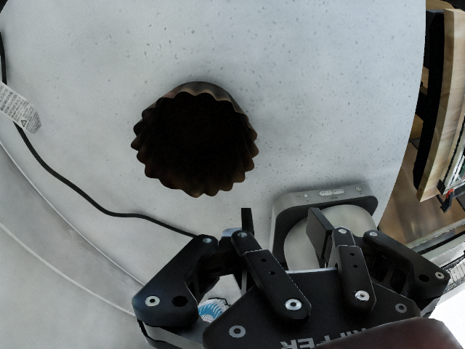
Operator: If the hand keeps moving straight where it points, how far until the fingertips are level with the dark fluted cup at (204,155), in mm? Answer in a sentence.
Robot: The forward offset of the dark fluted cup from the gripper's fingertips along the gripper's pointing direction is 122mm.
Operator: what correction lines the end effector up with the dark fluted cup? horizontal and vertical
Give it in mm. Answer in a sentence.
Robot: To aim the arm at the dark fluted cup, jog it 72mm to the left and 25mm up.
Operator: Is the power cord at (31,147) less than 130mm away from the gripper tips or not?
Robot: no
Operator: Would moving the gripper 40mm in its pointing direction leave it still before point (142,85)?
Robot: yes
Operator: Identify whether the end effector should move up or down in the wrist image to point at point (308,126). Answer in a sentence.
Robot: Pointing the TCP at point (308,126) means moving it in the image up.
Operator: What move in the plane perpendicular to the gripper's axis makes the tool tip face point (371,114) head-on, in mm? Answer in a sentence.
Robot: Lining up the fingers on point (371,114) means moving them 141mm to the right and 85mm up.
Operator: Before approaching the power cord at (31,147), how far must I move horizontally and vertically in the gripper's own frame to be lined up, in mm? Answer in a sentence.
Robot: To line the gripper up with the power cord at (31,147) in its own frame, it should move 302mm to the left and 52mm up.
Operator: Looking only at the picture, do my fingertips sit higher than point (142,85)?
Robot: No.
